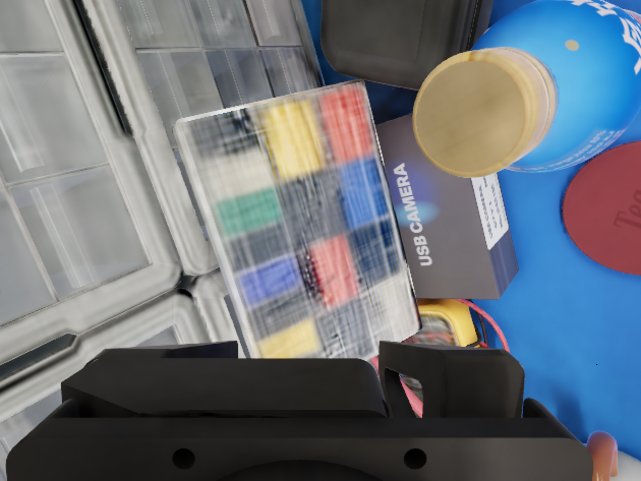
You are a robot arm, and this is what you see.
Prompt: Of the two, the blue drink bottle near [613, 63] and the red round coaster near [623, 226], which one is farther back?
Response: The red round coaster is more distant.

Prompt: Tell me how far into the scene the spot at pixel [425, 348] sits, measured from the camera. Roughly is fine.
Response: Approximately 11cm.

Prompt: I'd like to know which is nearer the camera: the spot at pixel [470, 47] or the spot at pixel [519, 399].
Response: That would be the spot at pixel [519, 399].

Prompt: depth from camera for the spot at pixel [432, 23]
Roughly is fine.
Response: 22cm or so.

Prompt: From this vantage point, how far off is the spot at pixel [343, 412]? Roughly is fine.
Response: It's about 7cm away.

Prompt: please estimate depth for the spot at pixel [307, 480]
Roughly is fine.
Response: Maybe 7cm.

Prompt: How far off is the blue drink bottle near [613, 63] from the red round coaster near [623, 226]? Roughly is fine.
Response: About 19cm.

